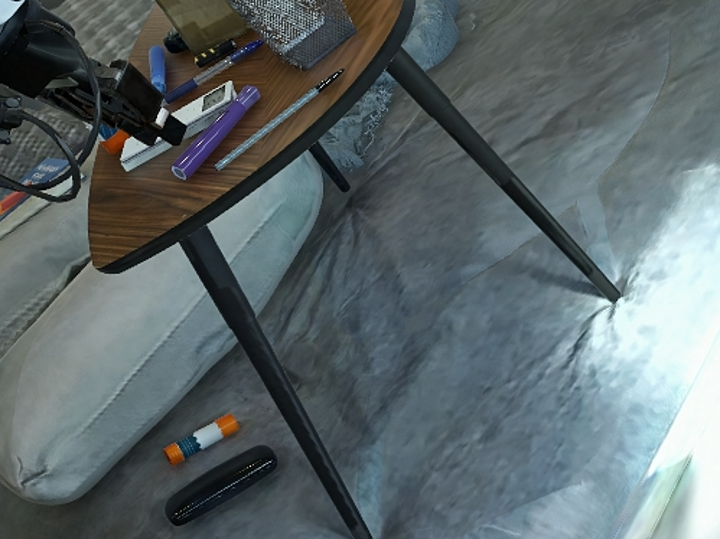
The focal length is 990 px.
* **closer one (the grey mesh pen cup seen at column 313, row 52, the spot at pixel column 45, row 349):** grey mesh pen cup seen at column 313, row 52
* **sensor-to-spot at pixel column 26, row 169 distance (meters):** 2.20
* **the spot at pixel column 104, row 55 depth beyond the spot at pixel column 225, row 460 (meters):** 1.05
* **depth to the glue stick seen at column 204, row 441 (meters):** 1.40
